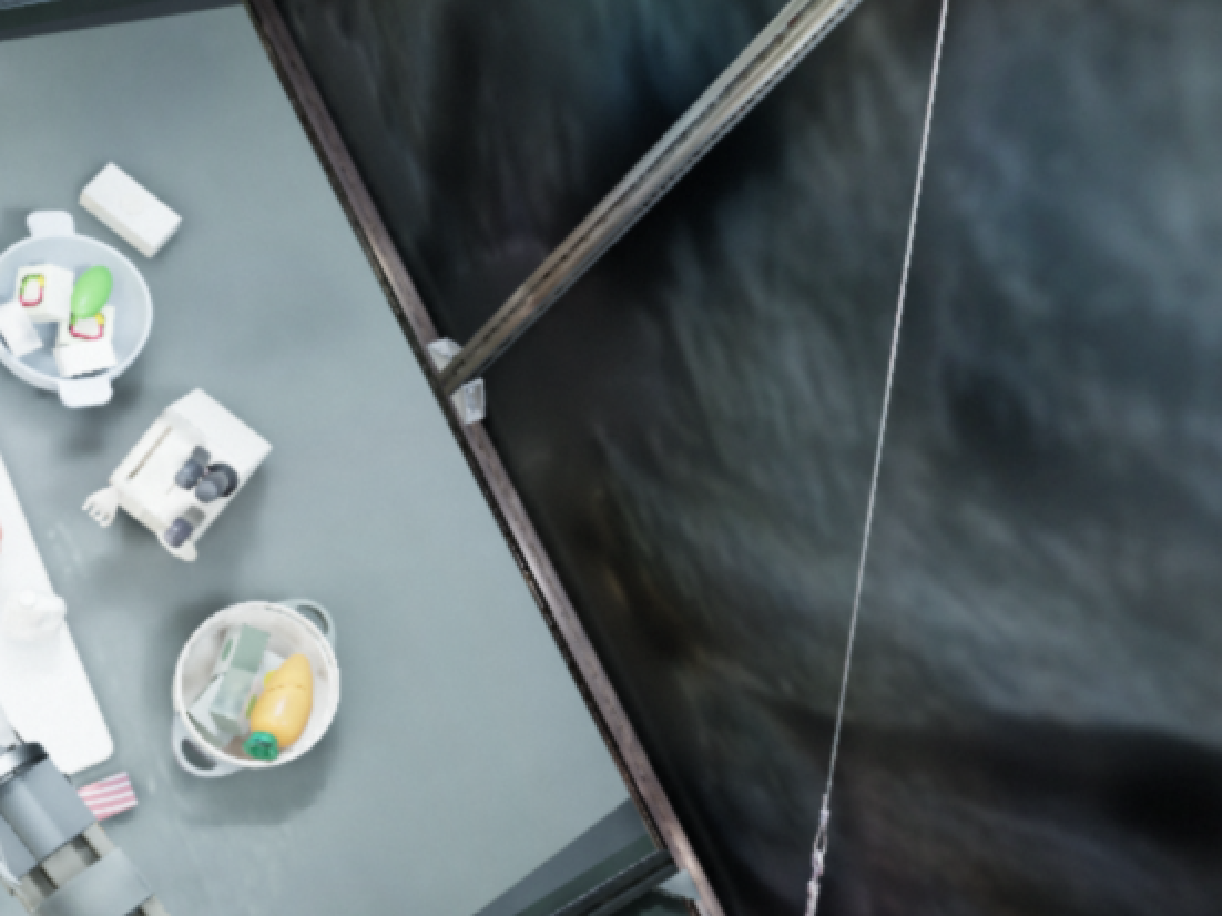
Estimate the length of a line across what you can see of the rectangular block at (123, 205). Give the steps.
Real size ≈ 7.1 cm
Edge pixels: (93, 181), (166, 239)
Size in the image = sqrt((166 - 93)^2 + (239 - 181)^2) = 93 px
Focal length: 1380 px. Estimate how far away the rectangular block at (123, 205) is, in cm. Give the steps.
Distance = focal length * real size / size in the image = 1380 * 7.1 / 93 = 105.4 cm
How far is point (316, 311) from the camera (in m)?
1.155
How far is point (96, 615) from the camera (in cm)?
100.8
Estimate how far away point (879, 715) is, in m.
0.883
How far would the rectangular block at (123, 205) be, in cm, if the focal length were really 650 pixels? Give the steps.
Distance = focal length * real size / size in the image = 650 * 7.1 / 93 = 49.6 cm
